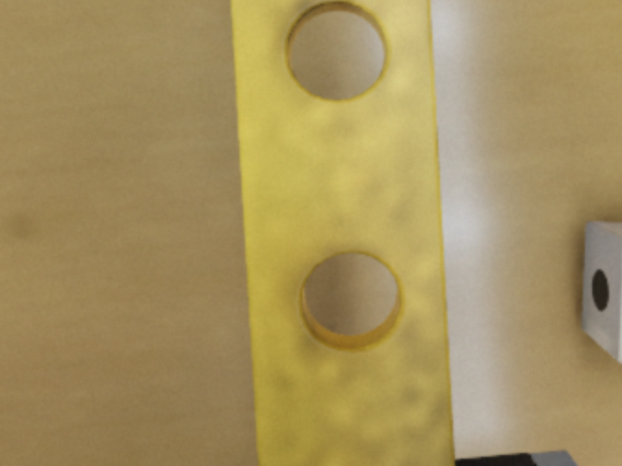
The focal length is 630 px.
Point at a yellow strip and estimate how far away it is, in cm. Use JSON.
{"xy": [307, 375], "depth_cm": 7.5}
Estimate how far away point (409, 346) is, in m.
0.076
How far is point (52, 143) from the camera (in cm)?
16.8
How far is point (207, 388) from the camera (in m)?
0.172
